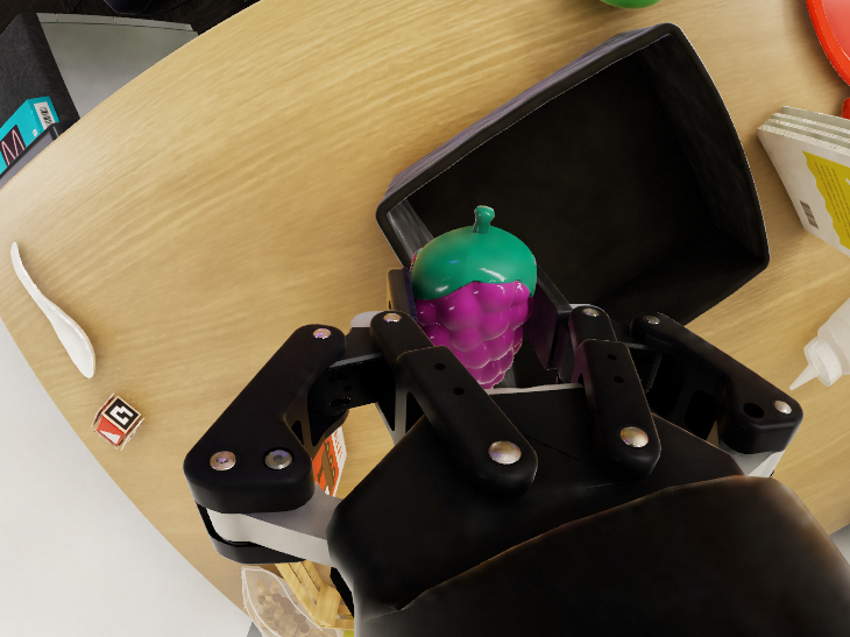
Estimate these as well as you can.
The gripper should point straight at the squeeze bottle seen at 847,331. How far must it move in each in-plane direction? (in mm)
310 mm right, then 49 mm down
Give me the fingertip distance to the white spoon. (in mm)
around 354 mm
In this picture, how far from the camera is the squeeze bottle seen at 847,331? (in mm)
around 216 mm
